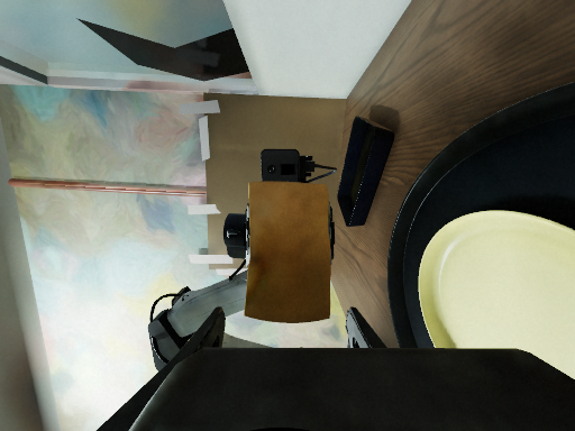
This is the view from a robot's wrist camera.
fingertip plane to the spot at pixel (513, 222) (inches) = 3
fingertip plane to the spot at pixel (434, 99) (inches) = 11
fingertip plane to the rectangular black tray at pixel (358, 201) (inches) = 14
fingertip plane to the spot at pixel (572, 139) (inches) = 3
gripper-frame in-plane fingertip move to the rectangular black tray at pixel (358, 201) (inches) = 7 to the right; 4 down
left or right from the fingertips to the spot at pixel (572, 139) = right
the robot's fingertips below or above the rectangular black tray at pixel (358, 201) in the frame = below
